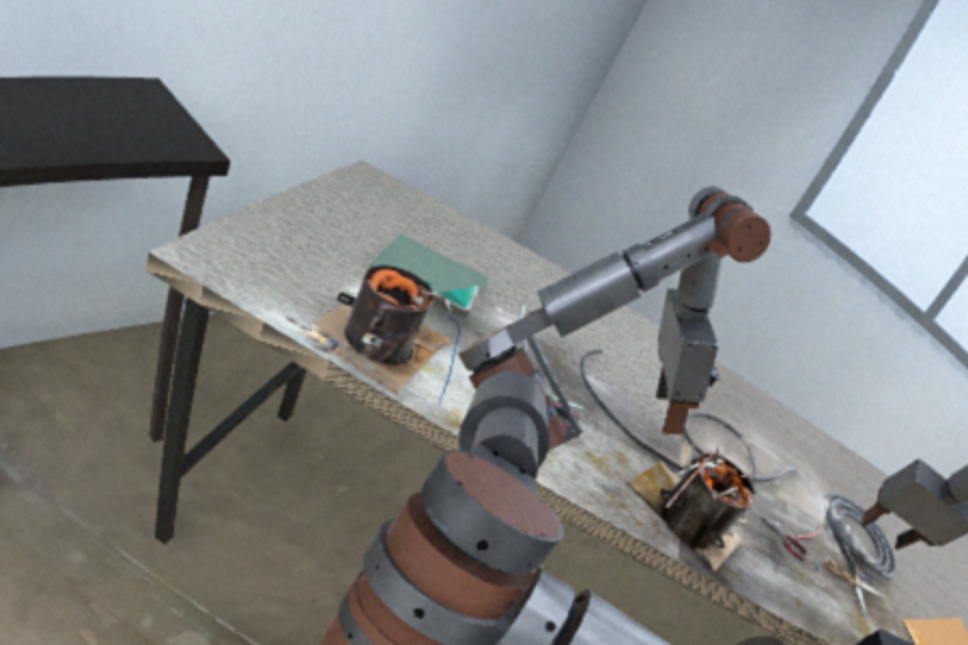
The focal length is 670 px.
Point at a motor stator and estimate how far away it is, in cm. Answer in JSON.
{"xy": [715, 482], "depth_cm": 111.5}
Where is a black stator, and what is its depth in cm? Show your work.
Position in the image: (373, 319)
Edge pixels: (350, 347), (421, 277)
Span in the image = sqrt((421 - 350)^2 + (347 - 277)^2) = 100 px
True span: about 17.2 cm
Distance from the camera = focal length * true span / span in the image = 670 * 17.2 / 100 = 115.2 cm
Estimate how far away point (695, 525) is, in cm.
105.7
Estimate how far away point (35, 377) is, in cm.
184.9
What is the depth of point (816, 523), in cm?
133.3
